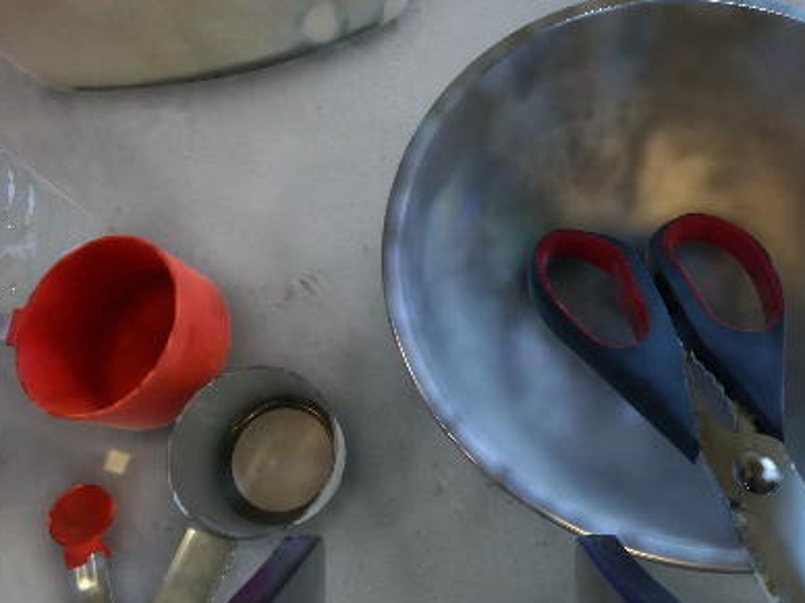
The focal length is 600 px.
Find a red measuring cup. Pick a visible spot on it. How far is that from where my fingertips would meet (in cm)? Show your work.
Where the fingertips would meet: pixel (450, 590), depth ≈ 10.7 cm
Red measuring cup: pixel (115, 324), depth ≈ 26.1 cm
Forward = object depth − fingertip depth = 26.1 − 10.7 = 15.4 cm
Right of the fingertips ≈ -14.7 cm
Down from the fingertips ≈ -5.0 cm
Distance = √(forward² + right² + down²) = √(15.4² + (-14.7)² + (-5.0)²) = 21.9 cm
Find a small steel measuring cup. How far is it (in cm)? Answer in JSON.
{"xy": [250, 446], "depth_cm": 24.5}
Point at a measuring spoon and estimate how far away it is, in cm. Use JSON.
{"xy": [81, 510], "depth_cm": 23.8}
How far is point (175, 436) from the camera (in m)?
0.215
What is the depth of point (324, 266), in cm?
27.0
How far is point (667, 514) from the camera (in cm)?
19.1
